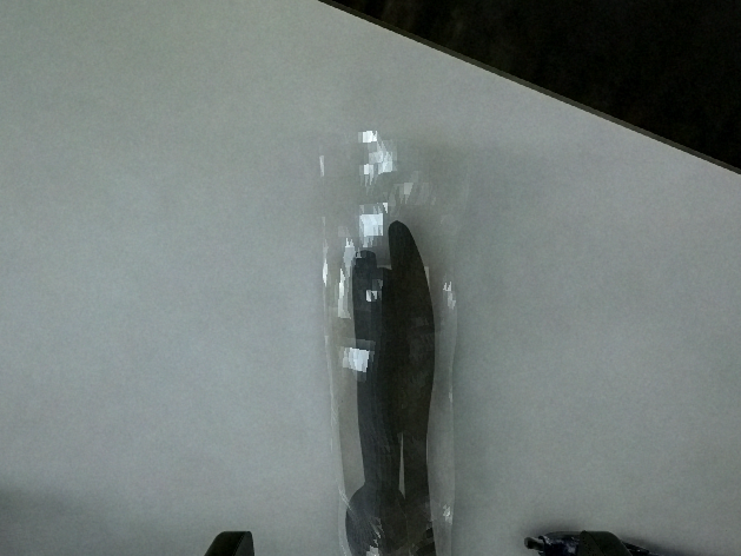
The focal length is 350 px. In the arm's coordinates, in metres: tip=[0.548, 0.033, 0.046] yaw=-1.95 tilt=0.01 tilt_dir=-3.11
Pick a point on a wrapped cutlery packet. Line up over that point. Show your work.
Wrapped cutlery packet: pixel (412, 318)
Going straight down, the gripper lands at: (404, 442)
Offset right in the picture ~ 0.004 m
Offset up in the picture ~ 0.046 m
Picture right, in the arm's axes = (cos(yaw), sin(yaw)) = (cos(-1.95), sin(-1.95)) = (-0.370, -0.929)
Picture up, in the arm's axes = (-sin(yaw), cos(yaw)) = (0.929, -0.370)
Move = offset right * picture right + offset up * picture up = 0.004 * (-0.370, -0.929) + 0.046 * (0.929, -0.370) = (0.041, -0.021) m
New position = tip + move = (0.548, 0.033) + (0.041, -0.021) = (0.589, 0.012) m
Length of the move = sqrt(0.041**2 + (-0.021)**2) = 0.046 m
Lined up before moving (within 0.02 m)? 0.046 >= 0.02, so no
